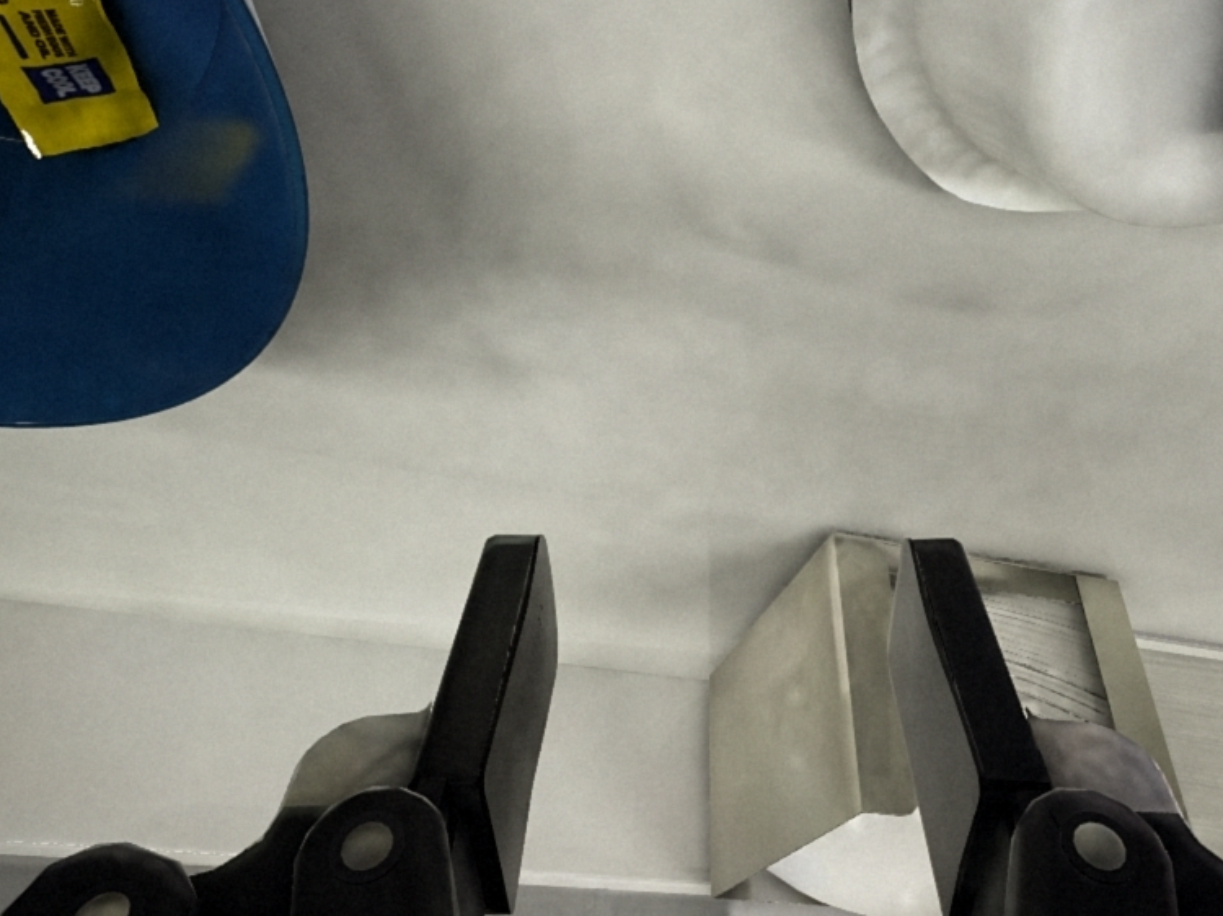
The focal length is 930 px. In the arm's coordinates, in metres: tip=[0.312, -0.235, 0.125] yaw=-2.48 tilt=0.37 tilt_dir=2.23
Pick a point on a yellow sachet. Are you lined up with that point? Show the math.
Yellow sachet: at (69, 35)
Going straight down, the gripper lands at: (710, 21)
Error right in the image ≈ -0.133 m
Error up in the image ≈ 0.003 m
Image right, in the arm's axes = (cos(yaw), sin(yaw)) = (cos(-2.48), sin(-2.48)) = (-0.789, -0.614)
Image up, in the arm's axes = (-sin(yaw), cos(yaw)) = (0.614, -0.789)
Move = error right × image right + error up × image up = -0.133 × (-0.789, -0.614) + 0.003 × (0.614, -0.789) = (0.107, 0.079) m
Goal = tip + move = (0.312, -0.235) + (0.107, 0.079) = (0.419, -0.156) m
Distance to move = √(0.107² + 0.079²) = 0.133 m
Lined up (within 0.02 m)? 0.133 ≥ 0.02, so no
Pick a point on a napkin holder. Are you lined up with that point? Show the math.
Napkin holder: at (777, 765)
Going straight down, the gripper lands at: (710, 21)
Error right in the image ≈ 0.030 m
Error up in the image ≈ -0.277 m
Image right, in the arm's axes = (cos(yaw), sin(yaw)) = (cos(-2.48), sin(-2.48)) = (-0.789, -0.614)
Image up, in the arm's axes = (-sin(yaw), cos(yaw)) = (0.614, -0.789)
Move = error right × image right + error up × image up = 0.030 × (-0.789, -0.614) + (-0.277) × (0.614, -0.789) = (-0.194, 0.200) m
Goal = tip + move = (0.312, -0.235) + (-0.194, 0.200) = (0.118, -0.035) m
Distance to move = √((-0.194)² + 0.200²) = 0.279 m
Lined up (within 0.02 m)? 0.279 ≥ 0.02, so no
